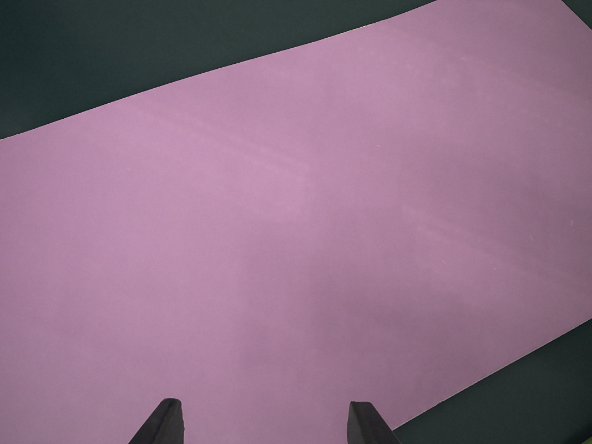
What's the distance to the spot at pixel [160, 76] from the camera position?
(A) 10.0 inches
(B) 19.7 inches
A
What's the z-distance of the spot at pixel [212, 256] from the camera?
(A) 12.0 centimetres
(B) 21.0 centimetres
B
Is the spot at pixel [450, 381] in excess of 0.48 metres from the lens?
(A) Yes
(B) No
B
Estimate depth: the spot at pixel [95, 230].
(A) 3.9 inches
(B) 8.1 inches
B
